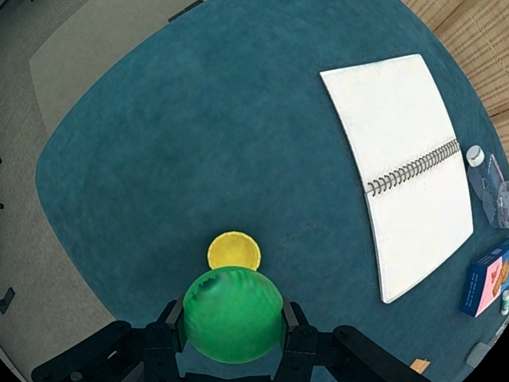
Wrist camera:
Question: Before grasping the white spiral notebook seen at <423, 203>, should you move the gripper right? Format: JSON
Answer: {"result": true}

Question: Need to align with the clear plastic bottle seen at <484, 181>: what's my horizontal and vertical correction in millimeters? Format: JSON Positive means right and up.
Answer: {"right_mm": 373, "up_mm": 69}

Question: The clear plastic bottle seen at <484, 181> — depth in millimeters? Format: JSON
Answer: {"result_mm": 176}

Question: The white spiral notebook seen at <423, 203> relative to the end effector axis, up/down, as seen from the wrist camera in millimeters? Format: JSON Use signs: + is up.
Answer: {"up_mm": 51}

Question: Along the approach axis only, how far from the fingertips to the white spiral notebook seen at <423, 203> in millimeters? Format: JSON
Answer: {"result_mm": 79}

